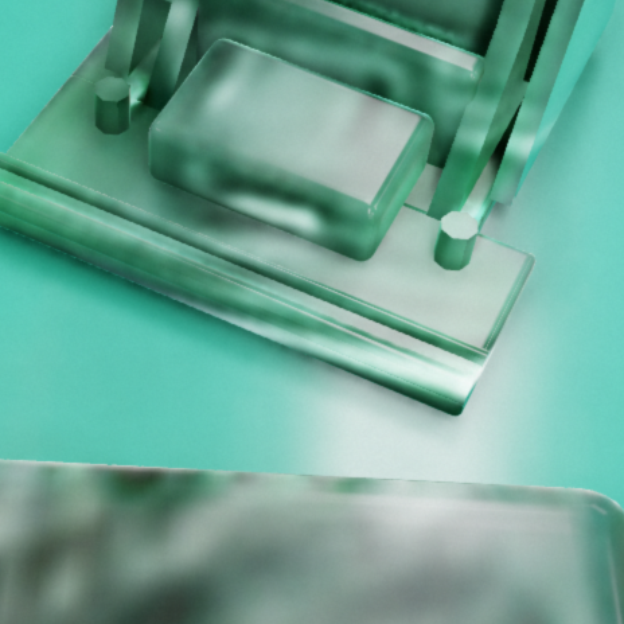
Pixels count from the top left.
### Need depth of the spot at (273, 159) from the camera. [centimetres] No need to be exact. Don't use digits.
Fifteen centimetres

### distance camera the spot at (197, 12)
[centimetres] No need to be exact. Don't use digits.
Sixteen centimetres

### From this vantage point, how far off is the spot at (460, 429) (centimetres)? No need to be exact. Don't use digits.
Fifteen centimetres

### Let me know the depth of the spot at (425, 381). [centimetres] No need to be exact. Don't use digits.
Fourteen centimetres

